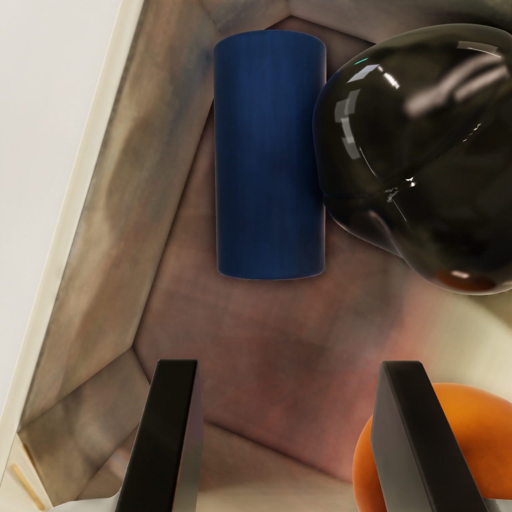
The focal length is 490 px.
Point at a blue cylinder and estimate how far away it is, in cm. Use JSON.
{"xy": [259, 117], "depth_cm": 11.3}
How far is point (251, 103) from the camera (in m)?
0.113
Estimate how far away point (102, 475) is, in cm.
11.6
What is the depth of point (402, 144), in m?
0.092
